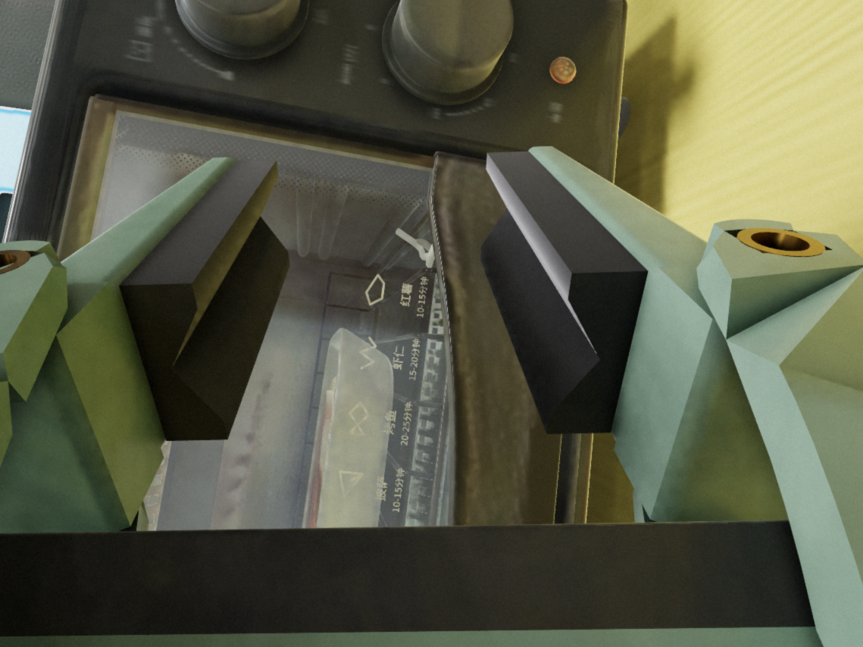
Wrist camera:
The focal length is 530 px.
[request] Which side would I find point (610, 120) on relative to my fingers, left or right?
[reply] right
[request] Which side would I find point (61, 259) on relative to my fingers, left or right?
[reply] left
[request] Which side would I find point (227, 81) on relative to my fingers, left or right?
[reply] left
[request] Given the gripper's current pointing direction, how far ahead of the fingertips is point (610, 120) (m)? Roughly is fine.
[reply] 0.08 meters
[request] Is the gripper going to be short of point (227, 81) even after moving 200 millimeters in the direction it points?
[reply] no
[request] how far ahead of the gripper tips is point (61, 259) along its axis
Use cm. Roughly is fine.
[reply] 3 centimeters
